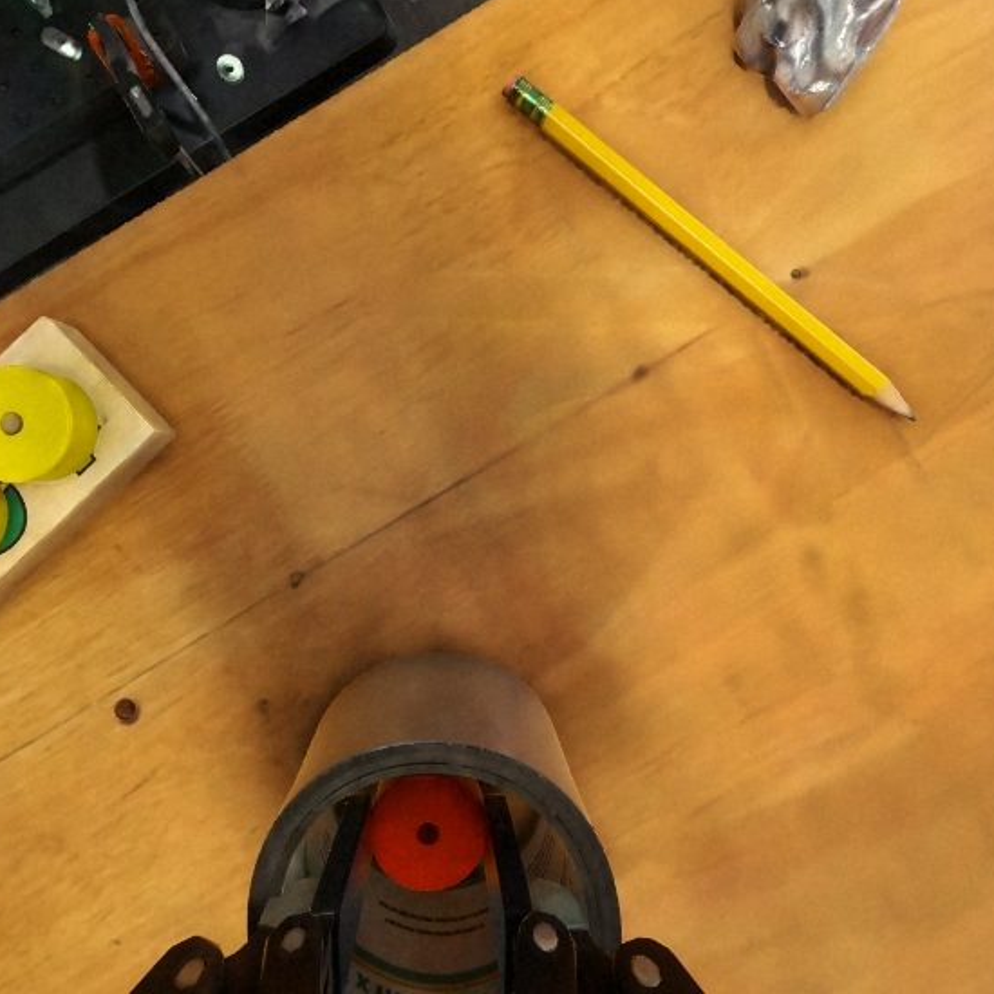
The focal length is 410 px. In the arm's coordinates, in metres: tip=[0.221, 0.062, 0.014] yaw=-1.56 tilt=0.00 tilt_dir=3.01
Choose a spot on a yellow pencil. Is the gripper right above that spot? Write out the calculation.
Yellow pencil: at (552, 123)
Spot straight below the gripper: (430, 778)
Gap right in the picture ≈ 0.042 m
Gap up in the picture ≈ 0.230 m
Picture right, in the arm's axes = (cos(yaw), sin(yaw)) = (cos(-1.56), sin(-1.56)) = (0.011, -1.000)
Picture up, in the arm's axes = (-sin(yaw), cos(yaw)) = (1.000, 0.011)
Move = gap right * picture right + gap up * picture up = 0.042 * (0.011, -1.000) + 0.230 * (1.000, 0.011) = (0.230, -0.039) m
New position = tip + move = (0.221, 0.062) + (0.230, -0.039) = (0.451, 0.023) m
Distance to move = sqrt(0.230^2 + (-0.039)^2) = 0.233 m
Lined up (within 0.02 m)? 0.233 >= 0.02, so no
